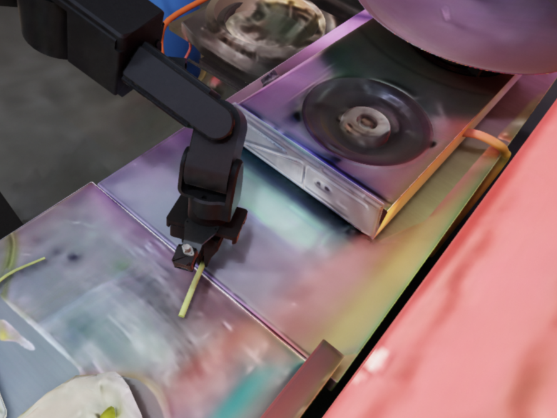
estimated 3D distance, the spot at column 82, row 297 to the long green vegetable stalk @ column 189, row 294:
155 millimetres
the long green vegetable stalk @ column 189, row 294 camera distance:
663 millimetres
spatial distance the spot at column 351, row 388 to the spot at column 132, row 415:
410 millimetres
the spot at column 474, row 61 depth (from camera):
932 millimetres
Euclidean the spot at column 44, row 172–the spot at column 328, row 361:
1671 millimetres
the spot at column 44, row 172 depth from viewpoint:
1845 millimetres
